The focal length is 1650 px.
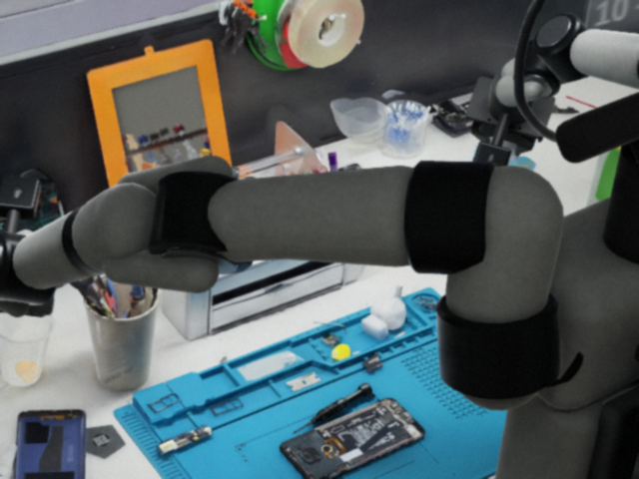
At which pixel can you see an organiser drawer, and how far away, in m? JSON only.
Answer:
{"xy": [289, 294], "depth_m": 2.043}

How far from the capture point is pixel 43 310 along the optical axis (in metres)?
1.730

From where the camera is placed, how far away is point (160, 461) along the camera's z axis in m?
1.830

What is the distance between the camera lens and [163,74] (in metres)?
2.095

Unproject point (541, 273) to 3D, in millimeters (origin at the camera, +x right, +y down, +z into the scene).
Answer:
(168, 26, 1248)

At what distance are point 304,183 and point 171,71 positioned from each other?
2.756ft

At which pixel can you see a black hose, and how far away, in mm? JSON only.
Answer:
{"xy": [544, 132], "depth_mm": 1888}

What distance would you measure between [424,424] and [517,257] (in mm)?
702

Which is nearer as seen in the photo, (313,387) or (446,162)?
(446,162)

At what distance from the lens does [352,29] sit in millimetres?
2125

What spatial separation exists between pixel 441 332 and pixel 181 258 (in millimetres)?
225

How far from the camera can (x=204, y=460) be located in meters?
1.836

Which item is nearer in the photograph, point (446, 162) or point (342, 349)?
point (446, 162)

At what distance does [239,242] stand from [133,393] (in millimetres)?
619

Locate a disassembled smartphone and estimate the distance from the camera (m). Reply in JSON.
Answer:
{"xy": [312, 437], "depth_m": 1.863}

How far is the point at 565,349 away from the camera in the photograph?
1324 mm

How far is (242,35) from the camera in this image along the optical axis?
211.0cm

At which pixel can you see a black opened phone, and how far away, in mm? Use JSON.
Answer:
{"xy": [368, 435], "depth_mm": 1873}

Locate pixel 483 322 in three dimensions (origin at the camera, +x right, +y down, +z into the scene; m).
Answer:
(0.126, 0.064, 1.259)

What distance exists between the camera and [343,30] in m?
2.119

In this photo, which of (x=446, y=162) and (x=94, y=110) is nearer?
(x=446, y=162)
